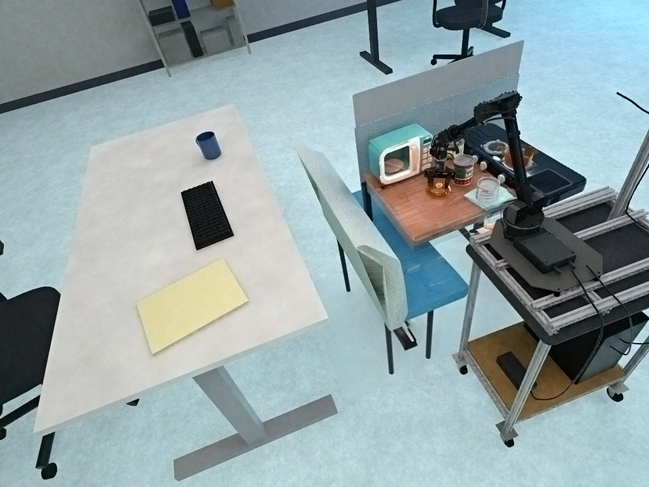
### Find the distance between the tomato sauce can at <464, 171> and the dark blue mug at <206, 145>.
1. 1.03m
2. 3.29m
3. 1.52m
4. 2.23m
1

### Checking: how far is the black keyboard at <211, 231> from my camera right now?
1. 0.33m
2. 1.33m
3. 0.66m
2

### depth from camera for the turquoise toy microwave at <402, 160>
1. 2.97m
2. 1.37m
2

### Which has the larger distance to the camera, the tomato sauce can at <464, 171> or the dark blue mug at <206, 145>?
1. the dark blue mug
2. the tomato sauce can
1

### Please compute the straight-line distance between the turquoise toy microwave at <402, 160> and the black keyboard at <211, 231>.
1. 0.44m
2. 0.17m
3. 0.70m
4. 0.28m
3

